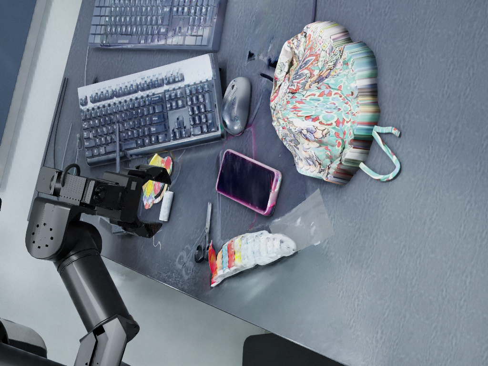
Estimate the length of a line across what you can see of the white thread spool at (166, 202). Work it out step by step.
Physical size: about 5.6 cm
Edge pixels: (163, 220), (169, 191)
Size in pixels = sqrt((169 - 163)^2 + (220 - 191)^2) = 30 px
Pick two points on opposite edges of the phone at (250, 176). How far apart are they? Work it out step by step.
Physical size: about 8.5 cm
Edge pixels: (239, 202), (258, 161)
Size in pixels = sqrt((258 - 239)^2 + (202 - 161)^2) = 45 px
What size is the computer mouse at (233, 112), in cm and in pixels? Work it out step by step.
Physical size: about 10.5 cm
Edge pixels: (231, 133), (239, 77)
Size in pixels = sqrt((239 - 231)^2 + (133 - 77)^2) = 57 px
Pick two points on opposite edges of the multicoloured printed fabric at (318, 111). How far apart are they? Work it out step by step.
Physical size: about 18.8 cm
Edge pixels: (273, 126), (377, 92)
Size in pixels = sqrt((377 - 273)^2 + (126 - 92)^2) = 109 px
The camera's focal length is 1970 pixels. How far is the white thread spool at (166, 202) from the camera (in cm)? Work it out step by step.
Depth = focal length * physical size / size in pixels = 1970 * 5.6 / 30 = 367.7 cm
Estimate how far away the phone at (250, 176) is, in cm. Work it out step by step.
Depth = focal length * physical size / size in pixels = 1970 * 8.5 / 45 = 372.1 cm
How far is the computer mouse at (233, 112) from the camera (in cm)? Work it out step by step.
Depth = focal length * physical size / size in pixels = 1970 * 10.5 / 57 = 362.9 cm
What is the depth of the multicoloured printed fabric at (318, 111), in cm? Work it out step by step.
Depth = focal length * physical size / size in pixels = 1970 * 18.8 / 109 = 339.8 cm
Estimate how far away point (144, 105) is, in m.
3.800
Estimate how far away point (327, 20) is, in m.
3.449
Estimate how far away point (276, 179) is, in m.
3.468
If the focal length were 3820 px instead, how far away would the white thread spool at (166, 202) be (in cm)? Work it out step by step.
Depth = focal length * physical size / size in pixels = 3820 * 5.6 / 30 = 713.1 cm
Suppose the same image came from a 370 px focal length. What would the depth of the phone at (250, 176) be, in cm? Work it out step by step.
Depth = focal length * physical size / size in pixels = 370 * 8.5 / 45 = 69.9 cm
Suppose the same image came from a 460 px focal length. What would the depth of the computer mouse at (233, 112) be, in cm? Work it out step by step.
Depth = focal length * physical size / size in pixels = 460 * 10.5 / 57 = 84.7 cm
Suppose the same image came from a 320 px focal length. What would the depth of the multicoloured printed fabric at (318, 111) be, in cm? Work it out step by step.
Depth = focal length * physical size / size in pixels = 320 * 18.8 / 109 = 55.2 cm
